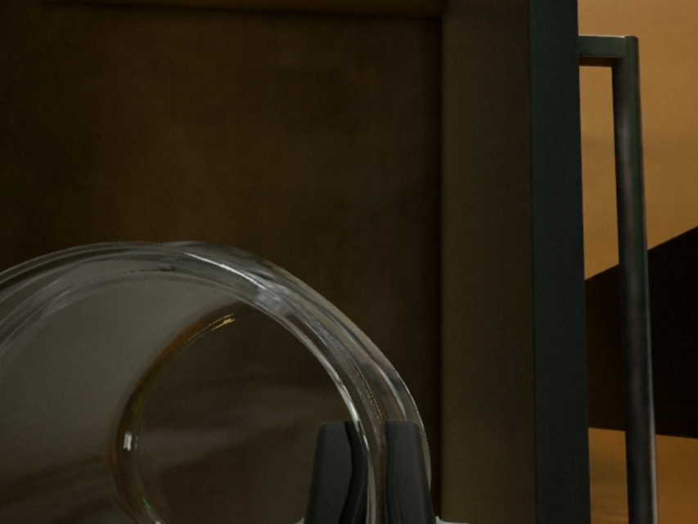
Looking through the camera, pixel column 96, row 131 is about 0.670 metres away.
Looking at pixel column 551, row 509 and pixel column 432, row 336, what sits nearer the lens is pixel column 551, row 509.
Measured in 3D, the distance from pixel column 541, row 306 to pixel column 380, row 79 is 0.352 metres.
